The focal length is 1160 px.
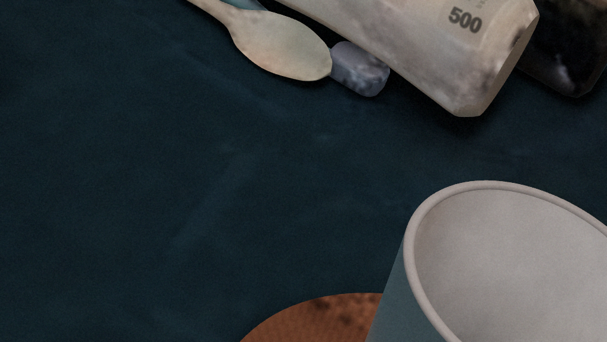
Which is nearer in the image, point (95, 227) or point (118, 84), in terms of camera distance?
point (95, 227)

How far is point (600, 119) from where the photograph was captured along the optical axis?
58.4 centimetres

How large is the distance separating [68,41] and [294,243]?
0.140m

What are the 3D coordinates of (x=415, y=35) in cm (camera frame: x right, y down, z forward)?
(5.0, -6.1, 51.7)

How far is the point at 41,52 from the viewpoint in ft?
1.630

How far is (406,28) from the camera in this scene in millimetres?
518

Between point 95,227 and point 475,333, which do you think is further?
point 95,227

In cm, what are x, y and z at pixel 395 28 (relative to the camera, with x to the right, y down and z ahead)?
(4.2, -6.4, 52.1)

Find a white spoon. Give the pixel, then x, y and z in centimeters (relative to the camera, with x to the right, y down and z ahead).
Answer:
[299, 54], at (-0.2, -5.4, 54.1)

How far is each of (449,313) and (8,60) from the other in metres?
0.223

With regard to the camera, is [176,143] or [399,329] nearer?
[399,329]

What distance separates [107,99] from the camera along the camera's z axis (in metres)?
0.488

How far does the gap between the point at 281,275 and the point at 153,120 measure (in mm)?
92

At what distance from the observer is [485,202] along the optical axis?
352 mm

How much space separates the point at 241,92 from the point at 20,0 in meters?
0.107

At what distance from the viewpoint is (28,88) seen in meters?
0.479

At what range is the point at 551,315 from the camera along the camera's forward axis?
0.369 meters

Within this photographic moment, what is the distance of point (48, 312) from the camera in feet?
1.315
